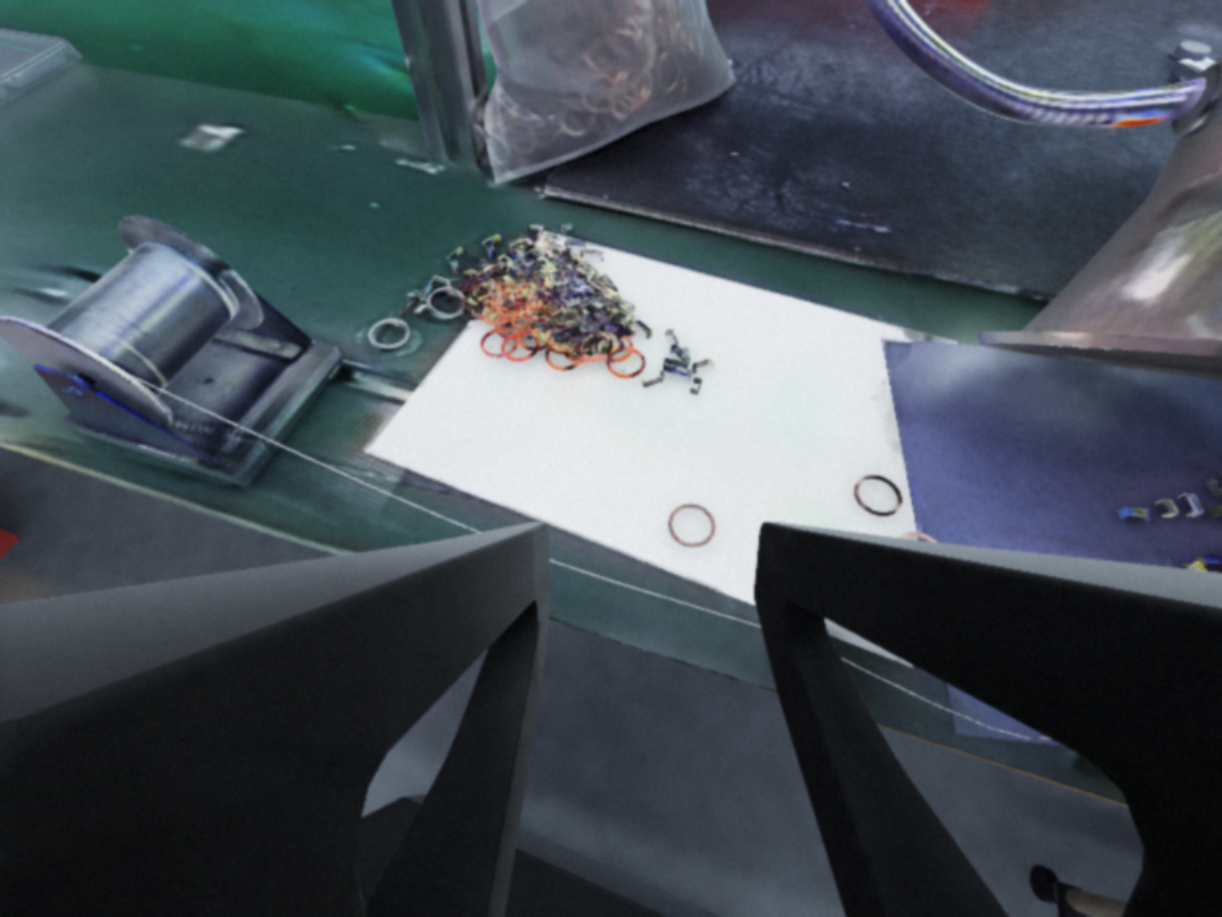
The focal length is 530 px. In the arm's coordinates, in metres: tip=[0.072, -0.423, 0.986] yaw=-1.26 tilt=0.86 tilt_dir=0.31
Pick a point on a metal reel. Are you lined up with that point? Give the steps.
Metal reel: pixel (159, 292)
Where the gripper would land if lowered straight down: (618, 756)
Error right in the picture ≈ -0.223 m
Error up in the picture ≈ 0.167 m
Picture right, in the arm's axes = (cos(yaw), sin(yaw)) = (cos(-1.26), sin(-1.26)) = (0.306, -0.952)
Picture up, in the arm's axes = (-sin(yaw), cos(yaw)) = (0.952, 0.306)
Move = error right * picture right + error up * picture up = -0.223 * (0.306, -0.952) + 0.167 * (0.952, 0.306) = (0.091, 0.263) m
Goal = tip + move = (0.072, -0.423) + (0.091, 0.263) = (0.163, -0.160) m
Length of the move = sqrt(0.091^2 + 0.263^2) = 0.278 m
Lined up (within 0.02 m)? 0.278 >= 0.02, so no
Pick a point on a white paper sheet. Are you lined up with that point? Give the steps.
White paper sheet: pixel (653, 444)
Where the gripper would land if lowered straight down: (618, 756)
Error right in the picture ≈ 0.016 m
Error up in the picture ≈ 0.127 m
Picture right, in the arm's axes = (cos(yaw), sin(yaw)) = (cos(-1.26), sin(-1.26)) = (0.306, -0.952)
Picture up, in the arm's axes = (-sin(yaw), cos(yaw)) = (0.952, 0.306)
Move = error right * picture right + error up * picture up = 0.016 * (0.306, -0.952) + 0.127 * (0.952, 0.306) = (0.126, 0.024) m
Goal = tip + move = (0.072, -0.423) + (0.126, 0.024) = (0.198, -0.399) m
Length of the move = sqrt(0.126^2 + 0.024^2) = 0.128 m
Lined up (within 0.02 m)? 0.128 >= 0.02, so no
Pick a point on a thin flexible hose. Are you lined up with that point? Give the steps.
Thin flexible hose: pixel (1140, 109)
Where the gripper would land if lowered straight down: (618, 756)
Error right in the picture ≈ 0.212 m
Error up in the picture ≈ 0.205 m
Picture right, in the arm's axes = (cos(yaw), sin(yaw)) = (cos(-1.26), sin(-1.26)) = (0.306, -0.952)
Picture up, in the arm's axes = (-sin(yaw), cos(yaw)) = (0.952, 0.306)
Move = error right * picture right + error up * picture up = 0.212 * (0.306, -0.952) + 0.205 * (0.952, 0.306) = (0.260, -0.139) m
Goal = tip + move = (0.072, -0.423) + (0.260, -0.139) = (0.332, -0.562) m
Length of the move = sqrt(0.260^2 + (-0.139)^2) = 0.295 m
Lined up (within 0.02 m)? 0.295 >= 0.02, so no
